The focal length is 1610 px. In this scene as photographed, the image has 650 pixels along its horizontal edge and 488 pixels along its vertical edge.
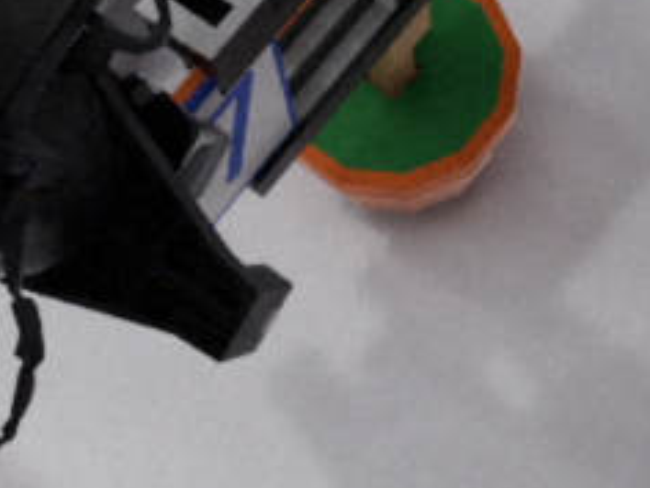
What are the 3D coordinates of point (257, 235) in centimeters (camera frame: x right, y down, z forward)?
(-2.6, -0.3, 61.9)

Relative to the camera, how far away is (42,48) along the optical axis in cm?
31.8

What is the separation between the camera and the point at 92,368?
0.61 meters

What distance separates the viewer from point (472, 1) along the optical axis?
0.59 m

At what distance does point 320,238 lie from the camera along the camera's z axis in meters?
0.61

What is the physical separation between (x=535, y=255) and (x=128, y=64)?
0.18 meters

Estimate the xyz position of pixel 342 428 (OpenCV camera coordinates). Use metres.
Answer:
(0.007, 0.068, 0.586)

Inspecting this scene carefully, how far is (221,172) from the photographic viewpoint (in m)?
0.48

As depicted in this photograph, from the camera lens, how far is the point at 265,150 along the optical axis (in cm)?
50.4

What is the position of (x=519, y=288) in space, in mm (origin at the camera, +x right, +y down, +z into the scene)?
(71, 16, 598)

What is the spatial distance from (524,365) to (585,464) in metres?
0.04

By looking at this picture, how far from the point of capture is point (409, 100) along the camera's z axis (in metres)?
0.58

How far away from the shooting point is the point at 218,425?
1.945 feet

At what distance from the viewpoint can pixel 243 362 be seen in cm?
60.1
